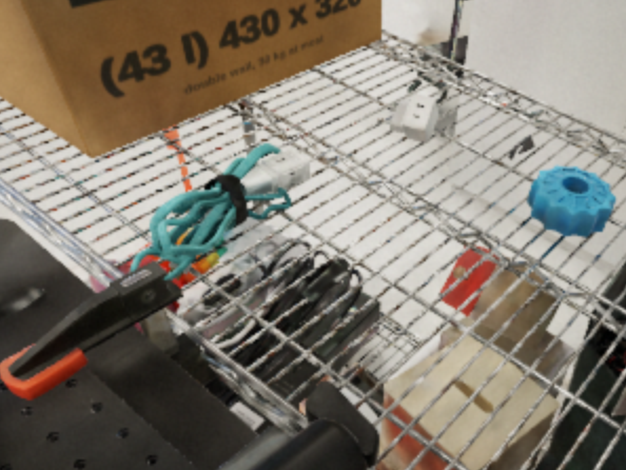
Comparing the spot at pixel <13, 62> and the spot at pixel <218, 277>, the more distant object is the spot at pixel <218, 277>.
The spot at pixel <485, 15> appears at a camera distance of 144 centimeters.
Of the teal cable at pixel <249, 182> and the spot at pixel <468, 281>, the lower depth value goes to the teal cable at pixel <249, 182>.
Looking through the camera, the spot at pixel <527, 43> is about 139 centimeters away.
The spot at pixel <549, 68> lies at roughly 138 centimeters from the camera.
